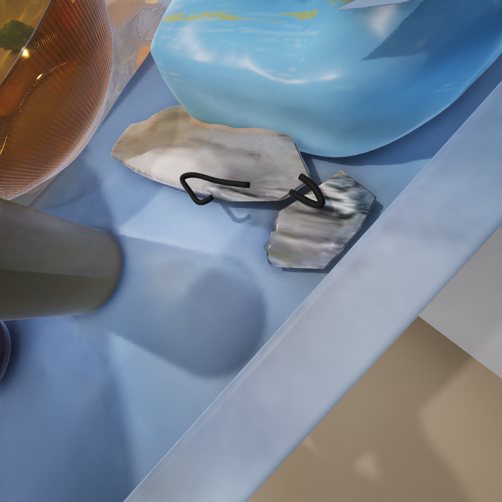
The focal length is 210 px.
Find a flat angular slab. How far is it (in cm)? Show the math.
Pixel: (318, 241)
Opposite edges: (279, 267), (354, 180)
Apparent size = √((354 − 279)² + (267 − 180)²) = 115 px
True size ≈ 6.5 cm
Depth = focal length × true size / apparent size = 210 × 6.5 / 115 = 11.9 cm
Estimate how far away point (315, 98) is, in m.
0.093
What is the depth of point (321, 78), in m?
0.088
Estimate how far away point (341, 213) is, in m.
0.114
